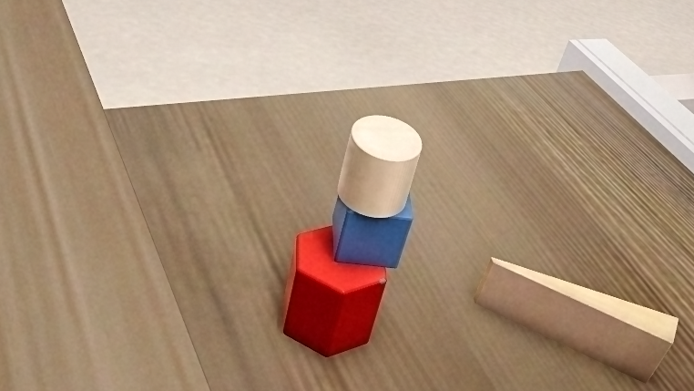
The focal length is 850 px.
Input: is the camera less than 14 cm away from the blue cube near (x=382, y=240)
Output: No.
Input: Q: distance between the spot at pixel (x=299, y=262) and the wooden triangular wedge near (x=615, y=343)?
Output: 15.4 cm.
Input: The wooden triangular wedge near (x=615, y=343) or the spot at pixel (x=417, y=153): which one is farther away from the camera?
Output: The wooden triangular wedge near (x=615, y=343).
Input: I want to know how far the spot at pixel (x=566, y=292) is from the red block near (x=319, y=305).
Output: 11.8 cm.
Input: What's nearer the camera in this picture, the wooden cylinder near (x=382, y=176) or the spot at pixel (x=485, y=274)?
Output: The wooden cylinder near (x=382, y=176).
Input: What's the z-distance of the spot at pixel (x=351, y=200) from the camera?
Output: 33.7 cm.
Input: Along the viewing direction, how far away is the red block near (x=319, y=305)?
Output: 35.4 cm.
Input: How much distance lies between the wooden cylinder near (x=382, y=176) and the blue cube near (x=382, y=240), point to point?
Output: 3.6 cm.
